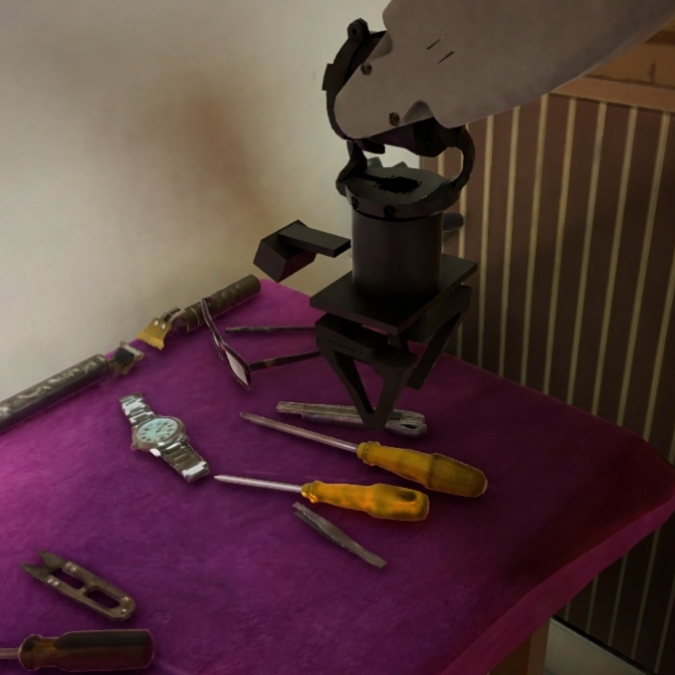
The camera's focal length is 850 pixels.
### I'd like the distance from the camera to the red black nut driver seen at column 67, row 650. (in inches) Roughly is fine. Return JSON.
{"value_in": 19}

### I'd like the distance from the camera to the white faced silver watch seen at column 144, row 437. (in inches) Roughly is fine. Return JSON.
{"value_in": 26}

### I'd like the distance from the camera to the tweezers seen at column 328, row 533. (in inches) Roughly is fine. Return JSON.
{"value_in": 23}

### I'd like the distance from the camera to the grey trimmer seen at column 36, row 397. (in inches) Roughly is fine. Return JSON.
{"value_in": 28}

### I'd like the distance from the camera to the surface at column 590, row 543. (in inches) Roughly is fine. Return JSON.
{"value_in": 24}

